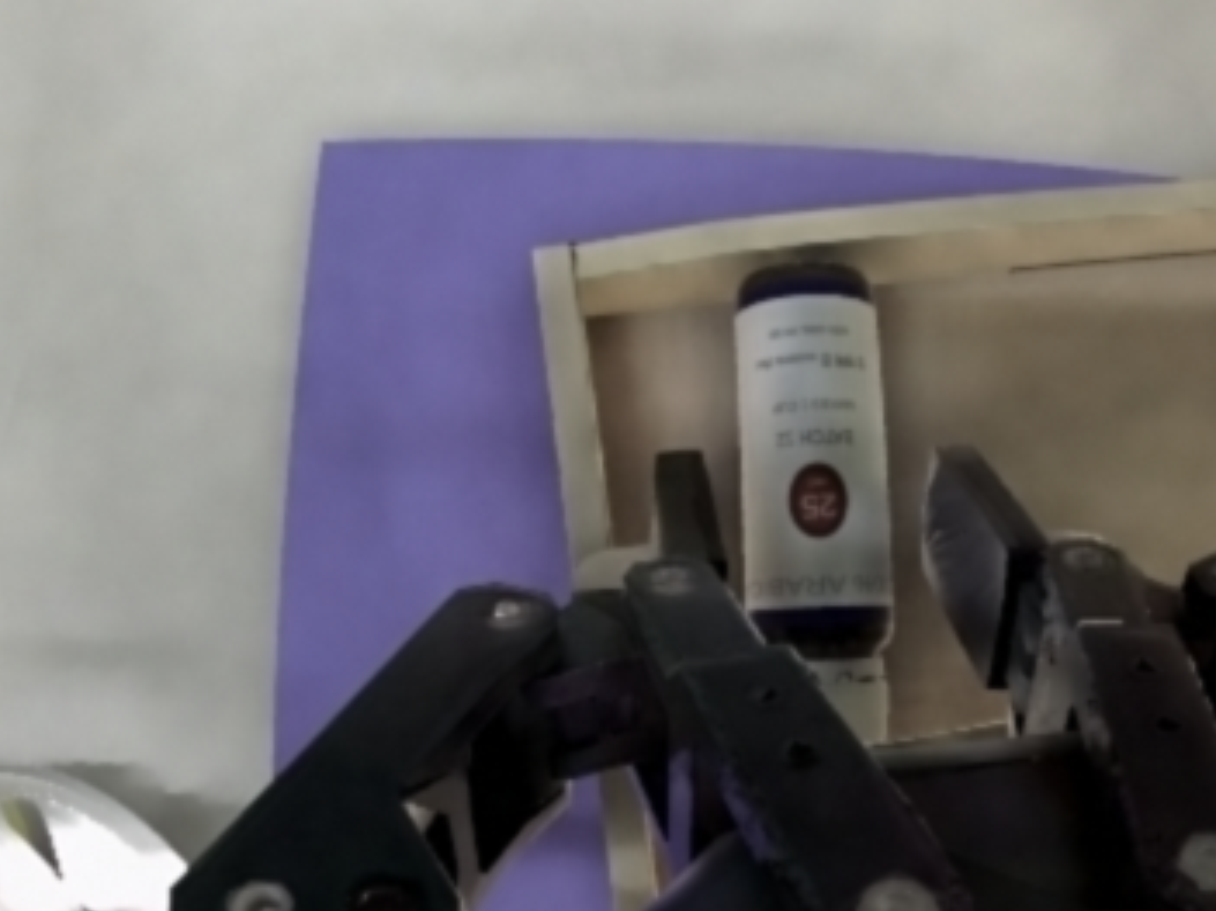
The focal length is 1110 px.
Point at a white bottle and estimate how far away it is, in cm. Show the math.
Location: (788, 358)
Edges: (806, 260), (821, 661)
Span in the image = √((821 - 806)² + (661 - 260)²) = 401 px
Actual span ≈ 6.4 cm
Depth = focal length · actual span / span in the image = 1110 · 6.4 / 401 = 17.7 cm
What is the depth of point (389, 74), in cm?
21.4
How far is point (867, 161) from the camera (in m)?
0.20
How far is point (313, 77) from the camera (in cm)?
21.5
